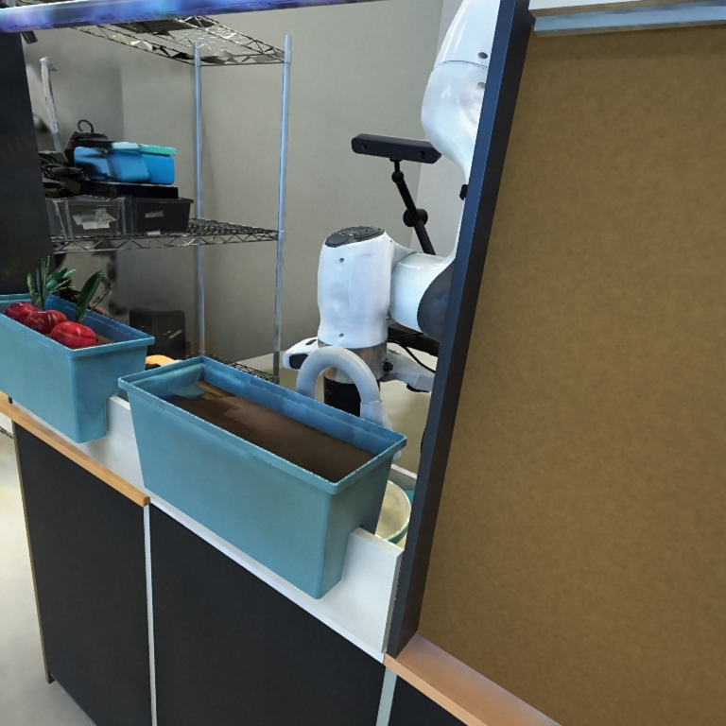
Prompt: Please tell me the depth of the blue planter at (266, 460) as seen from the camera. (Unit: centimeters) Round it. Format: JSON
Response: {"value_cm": 38}

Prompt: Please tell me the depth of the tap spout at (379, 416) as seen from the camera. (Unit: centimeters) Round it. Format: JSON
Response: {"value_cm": 45}

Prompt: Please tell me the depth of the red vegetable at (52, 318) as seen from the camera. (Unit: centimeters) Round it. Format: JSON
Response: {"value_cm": 64}

